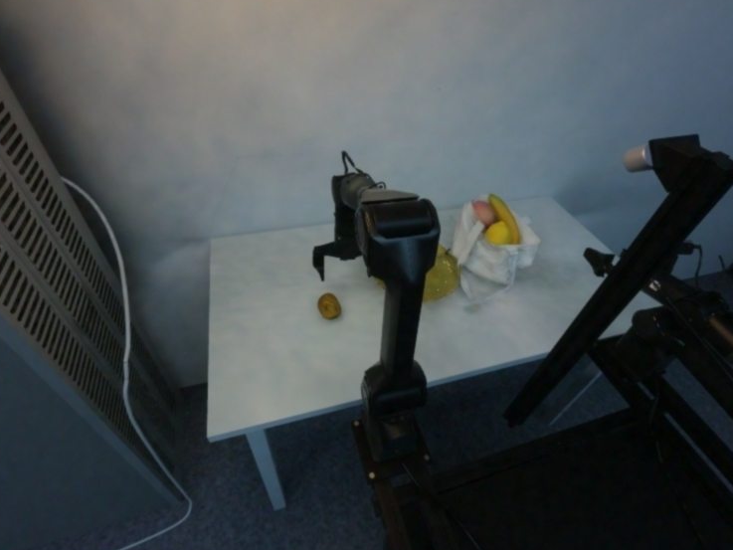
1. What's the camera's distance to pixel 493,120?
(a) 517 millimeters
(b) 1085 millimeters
b
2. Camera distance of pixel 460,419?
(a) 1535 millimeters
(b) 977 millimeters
a
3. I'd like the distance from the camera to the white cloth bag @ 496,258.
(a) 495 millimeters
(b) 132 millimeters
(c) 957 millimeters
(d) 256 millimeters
c
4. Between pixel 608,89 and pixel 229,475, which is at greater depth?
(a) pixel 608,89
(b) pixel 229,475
b
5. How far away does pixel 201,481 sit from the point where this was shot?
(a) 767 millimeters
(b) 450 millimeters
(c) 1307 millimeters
c
